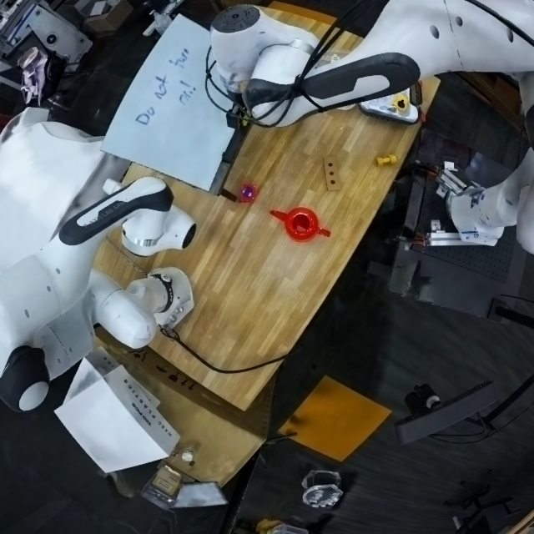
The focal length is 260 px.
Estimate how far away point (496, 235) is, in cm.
57.0
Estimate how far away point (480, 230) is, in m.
0.56
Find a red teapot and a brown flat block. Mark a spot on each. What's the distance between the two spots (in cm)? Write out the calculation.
Red teapot: at (304, 219), depth ~ 81.5 cm
Brown flat block: at (331, 169), depth ~ 78.2 cm
Difference in the image plane ~ 18.2 cm
Depth difference = 81.5 - 78.2 = 3.3 cm
Total distance = sqrt(difference in the image plane**2 + depth difference**2) = sqrt(18.2**2 + 3.3**2) = 18.5 cm
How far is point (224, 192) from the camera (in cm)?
72.3
